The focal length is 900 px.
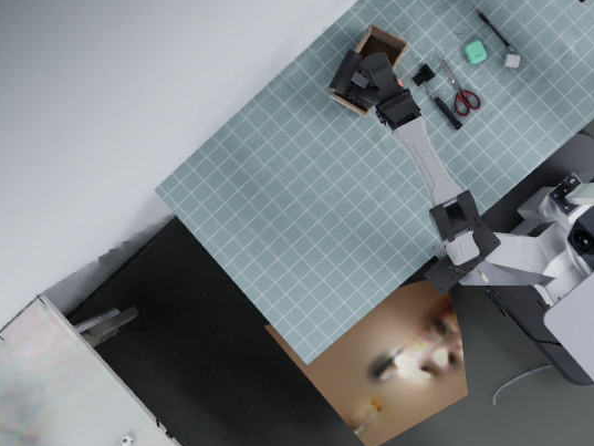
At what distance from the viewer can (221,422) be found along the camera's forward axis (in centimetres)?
306.2

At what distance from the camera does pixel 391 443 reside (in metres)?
3.027

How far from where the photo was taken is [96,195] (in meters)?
1.847

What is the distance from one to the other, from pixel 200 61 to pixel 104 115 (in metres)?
0.242

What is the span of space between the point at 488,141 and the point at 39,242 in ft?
3.623

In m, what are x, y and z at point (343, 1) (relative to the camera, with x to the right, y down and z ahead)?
(0.109, -0.517, 2.112)

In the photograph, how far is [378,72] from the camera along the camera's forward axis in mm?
1844

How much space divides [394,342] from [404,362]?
2.48 inches

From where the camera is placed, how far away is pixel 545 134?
222.5cm

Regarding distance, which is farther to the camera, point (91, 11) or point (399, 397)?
point (399, 397)

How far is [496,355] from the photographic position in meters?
2.994

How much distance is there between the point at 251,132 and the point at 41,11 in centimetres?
135.0

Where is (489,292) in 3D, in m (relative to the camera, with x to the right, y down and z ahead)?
(0.477, 0.173, 2.222)

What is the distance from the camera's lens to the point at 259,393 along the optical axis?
3.051 metres

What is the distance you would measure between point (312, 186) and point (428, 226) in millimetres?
308

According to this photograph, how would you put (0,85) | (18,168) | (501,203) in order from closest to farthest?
(0,85)
(18,168)
(501,203)

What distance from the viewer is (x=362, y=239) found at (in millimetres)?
2263

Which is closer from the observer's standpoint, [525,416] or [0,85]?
[0,85]

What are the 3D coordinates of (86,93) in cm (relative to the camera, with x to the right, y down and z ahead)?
(-29.1, -17.9, 125.9)

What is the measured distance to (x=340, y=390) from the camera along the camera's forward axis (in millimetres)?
2549

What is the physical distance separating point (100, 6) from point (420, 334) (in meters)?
1.696

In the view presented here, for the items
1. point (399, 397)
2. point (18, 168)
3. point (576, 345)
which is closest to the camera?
point (18, 168)

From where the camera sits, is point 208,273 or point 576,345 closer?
point 576,345
